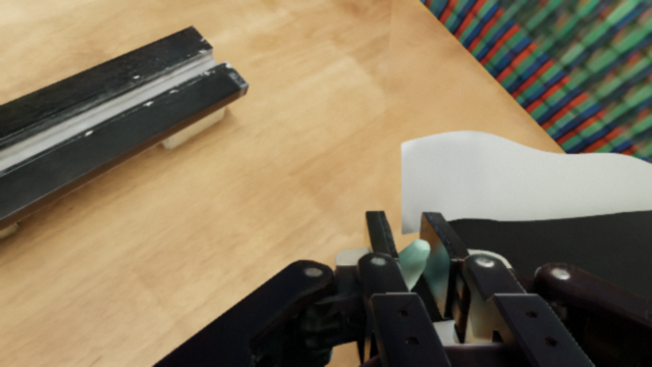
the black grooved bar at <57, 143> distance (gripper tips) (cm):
22.9
